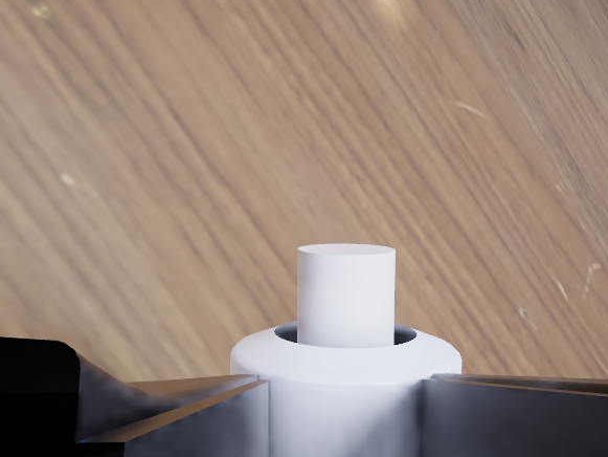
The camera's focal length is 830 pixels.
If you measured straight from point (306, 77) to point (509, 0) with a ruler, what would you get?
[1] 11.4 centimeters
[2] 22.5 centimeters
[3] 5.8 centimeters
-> [1]
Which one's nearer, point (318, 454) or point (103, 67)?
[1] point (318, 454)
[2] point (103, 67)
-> [1]
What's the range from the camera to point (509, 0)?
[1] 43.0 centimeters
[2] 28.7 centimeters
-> [2]
